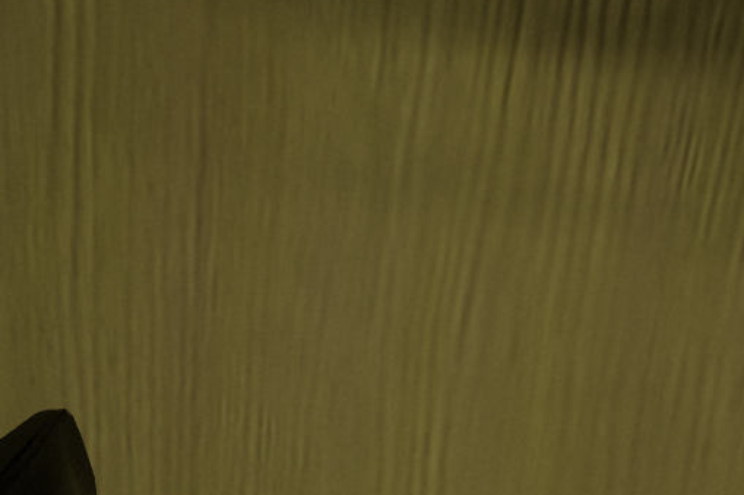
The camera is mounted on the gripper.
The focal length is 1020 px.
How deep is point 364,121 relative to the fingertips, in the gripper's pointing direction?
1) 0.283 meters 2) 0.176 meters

2)

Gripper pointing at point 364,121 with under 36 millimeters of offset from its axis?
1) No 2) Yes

1)

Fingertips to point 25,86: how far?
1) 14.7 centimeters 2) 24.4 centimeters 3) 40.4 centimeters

2)

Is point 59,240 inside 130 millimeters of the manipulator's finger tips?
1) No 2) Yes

1)

